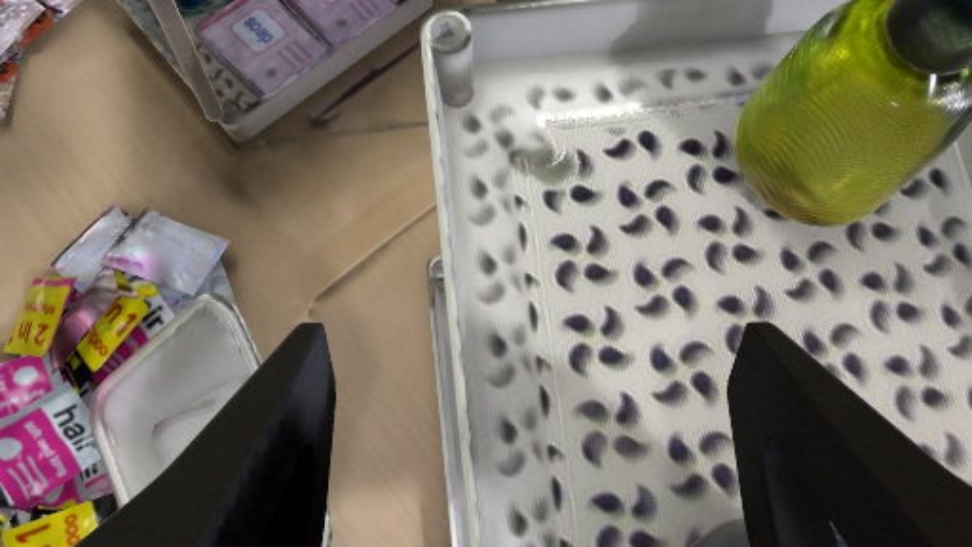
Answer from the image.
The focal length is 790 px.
Input: is the shampoo sachet seen at column 179, row 255 thinner than 4 cm across
Return a boolean.
Output: false
